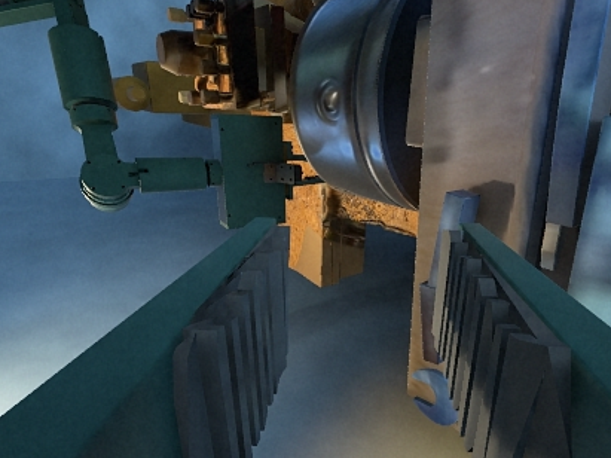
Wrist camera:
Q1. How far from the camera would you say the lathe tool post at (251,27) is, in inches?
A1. It's about 26.0in away.

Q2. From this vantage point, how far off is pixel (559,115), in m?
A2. I'd say 0.161m.

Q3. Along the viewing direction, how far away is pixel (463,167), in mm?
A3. About 230mm.

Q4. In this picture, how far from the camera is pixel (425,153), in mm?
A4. 252mm from the camera.

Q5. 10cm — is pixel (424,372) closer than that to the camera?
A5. No.

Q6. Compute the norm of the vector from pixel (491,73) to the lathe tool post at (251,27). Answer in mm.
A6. roughly 534mm

